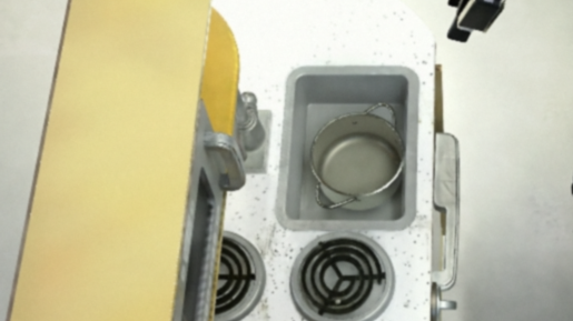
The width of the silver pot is 0.13 meters.
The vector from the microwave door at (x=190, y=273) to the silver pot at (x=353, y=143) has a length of 0.54 meters.
